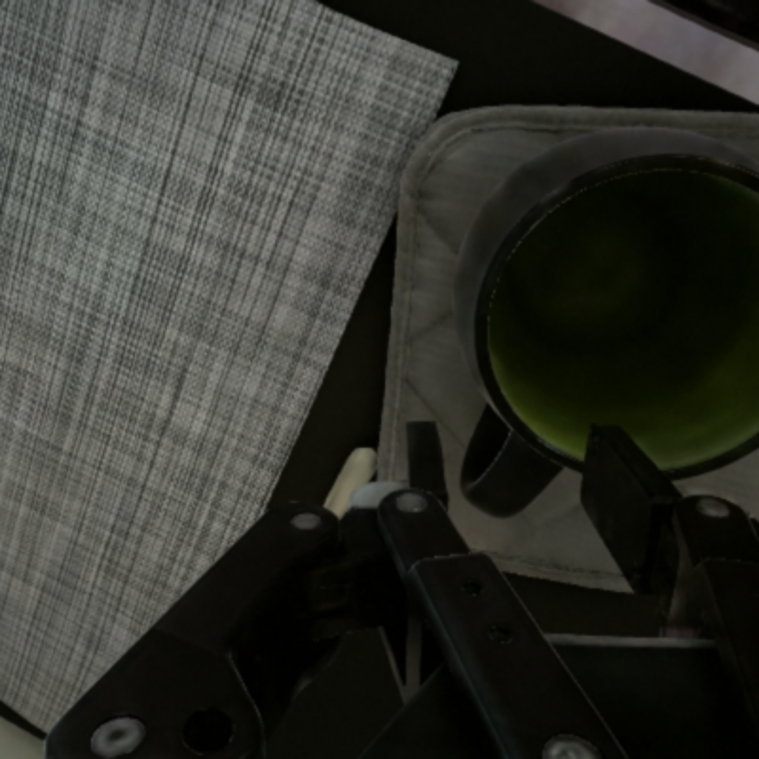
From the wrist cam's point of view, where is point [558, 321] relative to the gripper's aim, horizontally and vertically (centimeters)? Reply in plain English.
Needs 4.3 centimeters right and 0.2 centimeters up to point at point [558, 321].
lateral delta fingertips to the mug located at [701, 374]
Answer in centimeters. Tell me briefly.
Maybe 8.4 centimeters right.
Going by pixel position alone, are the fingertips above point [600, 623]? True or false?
True.
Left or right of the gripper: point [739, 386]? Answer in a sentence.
It's right for point [739, 386].
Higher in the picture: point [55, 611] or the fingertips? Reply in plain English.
The fingertips are higher in the picture.
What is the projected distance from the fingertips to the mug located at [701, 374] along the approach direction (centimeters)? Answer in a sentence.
That'd be 8.3 centimeters.
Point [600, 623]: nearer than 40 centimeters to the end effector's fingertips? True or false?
True
